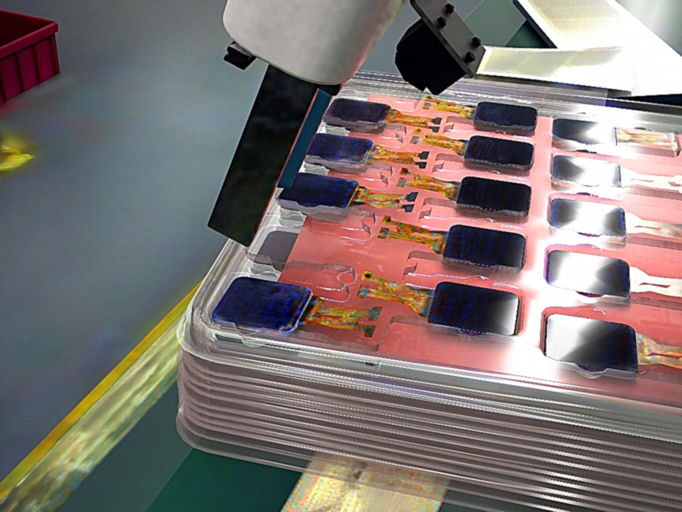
Find the depth of the spot at (471, 181). Answer: 0.49 metres
Need the farther of the spot at (638, 73) and the black screen at (481, 249) from the camera. Answer: The spot at (638, 73)
How far off is the black screen at (481, 249) from the spot at (174, 218)? Answer: 1.61 metres
What's the range from the camera to the spot at (190, 277)? Answer: 1.80 metres
How far are the spot at (154, 289) and the spot at (585, 274) from each other? Answer: 1.43 metres
